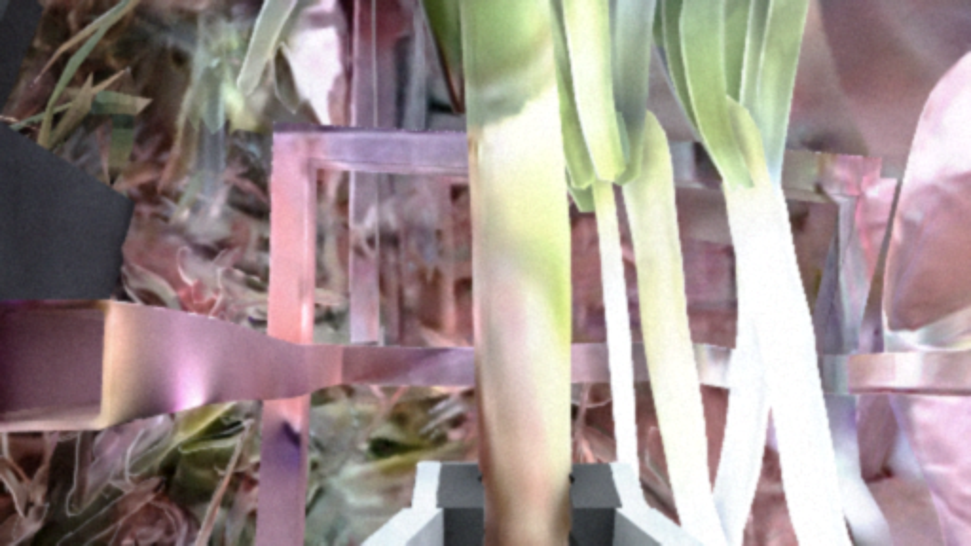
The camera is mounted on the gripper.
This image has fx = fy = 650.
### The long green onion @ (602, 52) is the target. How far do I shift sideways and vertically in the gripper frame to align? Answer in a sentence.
The gripper should go 50 mm to the right and 90 mm up.

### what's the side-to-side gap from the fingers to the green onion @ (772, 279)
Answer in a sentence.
I'd say 134 mm to the right.

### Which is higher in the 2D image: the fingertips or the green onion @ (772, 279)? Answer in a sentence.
The green onion @ (772, 279) is higher in the 2D image.

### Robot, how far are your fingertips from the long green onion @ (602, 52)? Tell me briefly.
Around 245 mm, I'd say.

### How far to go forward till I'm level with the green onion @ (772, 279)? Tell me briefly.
Approximately 181 mm.

